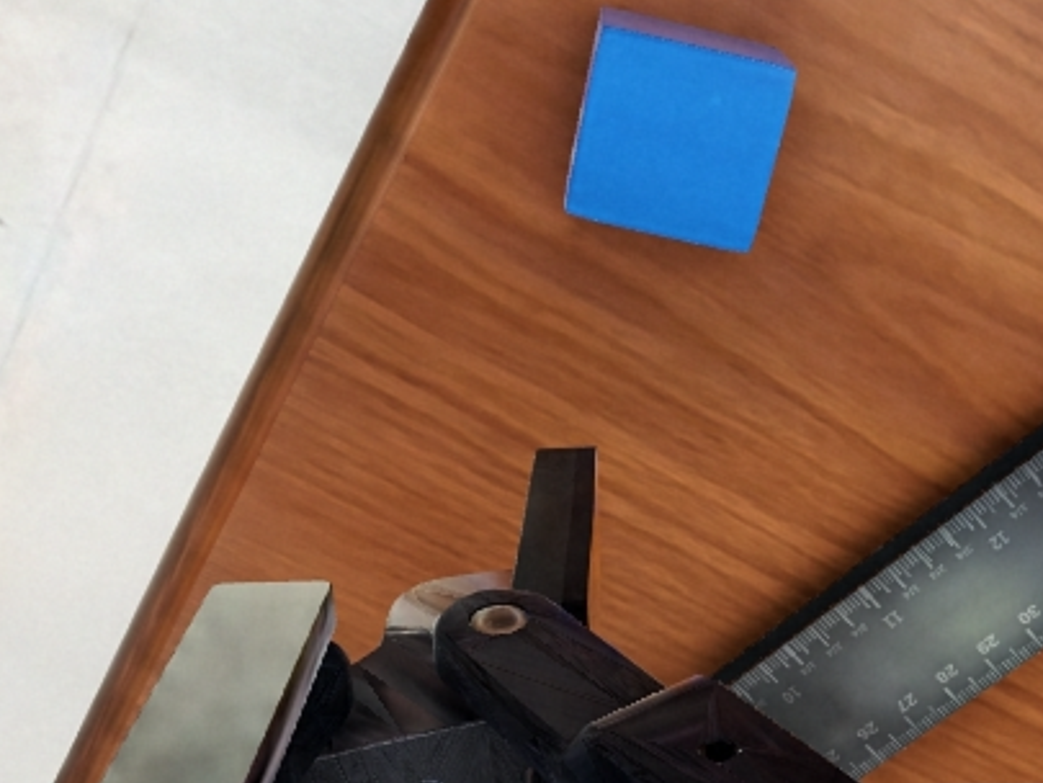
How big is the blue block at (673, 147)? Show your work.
Physical size ≈ 3.4 cm
Endpoints: (654, 233), (701, 28)
Size in pixels = √((701 − 654)² + (233 − 28)²) = 210 px
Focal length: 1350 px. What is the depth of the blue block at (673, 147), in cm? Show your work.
Depth = focal length × physical size / size in pixels = 1350 × 3.4 / 210 = 21.9 cm
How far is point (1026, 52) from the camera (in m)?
0.23
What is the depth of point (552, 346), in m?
0.25
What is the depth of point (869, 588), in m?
0.26
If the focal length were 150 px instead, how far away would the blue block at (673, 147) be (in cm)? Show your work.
Depth = focal length × physical size / size in pixels = 150 × 3.4 / 210 = 2.4 cm
